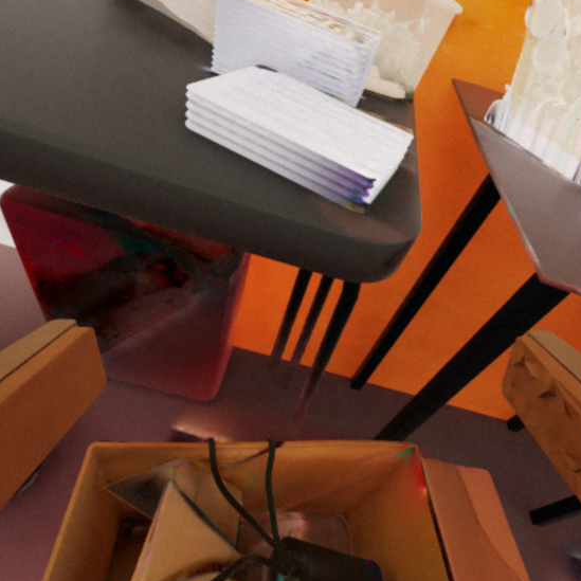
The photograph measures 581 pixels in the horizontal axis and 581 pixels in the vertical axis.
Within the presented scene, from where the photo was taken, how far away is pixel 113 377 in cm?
87.8

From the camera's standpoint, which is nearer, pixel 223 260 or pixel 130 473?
pixel 130 473

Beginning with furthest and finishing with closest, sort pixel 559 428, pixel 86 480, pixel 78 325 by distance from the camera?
pixel 78 325
pixel 86 480
pixel 559 428

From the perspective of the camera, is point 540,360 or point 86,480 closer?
point 540,360

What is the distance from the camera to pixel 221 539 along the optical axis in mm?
267

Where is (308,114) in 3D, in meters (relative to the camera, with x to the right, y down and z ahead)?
(0.014, -0.123, 0.266)

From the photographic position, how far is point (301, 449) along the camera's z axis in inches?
11.08

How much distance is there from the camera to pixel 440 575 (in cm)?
24.3

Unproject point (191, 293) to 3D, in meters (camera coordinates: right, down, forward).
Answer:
(-0.164, 0.008, 0.633)

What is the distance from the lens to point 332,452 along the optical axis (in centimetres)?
29.2

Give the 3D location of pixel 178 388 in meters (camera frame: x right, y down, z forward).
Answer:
(-0.256, 0.231, 0.868)

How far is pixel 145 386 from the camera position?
34.87 inches

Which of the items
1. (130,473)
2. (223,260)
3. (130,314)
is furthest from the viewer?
(130,314)

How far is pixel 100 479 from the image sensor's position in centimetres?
27.3

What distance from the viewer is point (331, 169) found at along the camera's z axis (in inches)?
8.93

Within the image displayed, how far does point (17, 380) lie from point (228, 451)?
0.245m

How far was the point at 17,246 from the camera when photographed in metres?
0.630

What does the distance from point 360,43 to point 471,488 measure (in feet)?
1.267

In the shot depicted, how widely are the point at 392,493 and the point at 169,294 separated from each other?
47.2 cm

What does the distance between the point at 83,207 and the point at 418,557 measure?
2.052ft

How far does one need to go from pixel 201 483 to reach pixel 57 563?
0.098 m

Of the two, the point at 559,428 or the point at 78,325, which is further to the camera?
the point at 78,325

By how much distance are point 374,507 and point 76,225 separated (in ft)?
1.813
